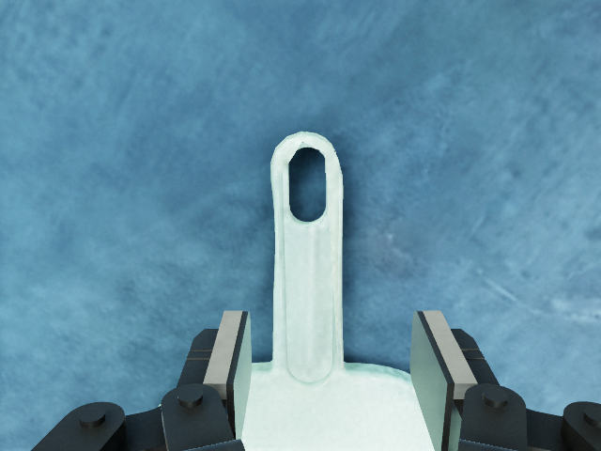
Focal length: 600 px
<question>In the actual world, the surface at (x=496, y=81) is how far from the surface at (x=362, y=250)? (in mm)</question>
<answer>64 mm</answer>
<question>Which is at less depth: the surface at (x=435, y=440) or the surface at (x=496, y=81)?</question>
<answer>the surface at (x=435, y=440)</answer>
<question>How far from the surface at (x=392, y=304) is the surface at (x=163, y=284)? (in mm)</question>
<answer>74 mm</answer>
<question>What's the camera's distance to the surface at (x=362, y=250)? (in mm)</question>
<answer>189 mm</answer>
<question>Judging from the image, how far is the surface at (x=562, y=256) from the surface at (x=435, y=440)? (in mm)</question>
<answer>82 mm</answer>
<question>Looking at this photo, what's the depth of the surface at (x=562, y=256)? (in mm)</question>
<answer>190 mm</answer>
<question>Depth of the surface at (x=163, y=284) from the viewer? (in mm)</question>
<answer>192 mm</answer>
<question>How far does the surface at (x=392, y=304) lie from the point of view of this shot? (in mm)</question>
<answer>195 mm</answer>
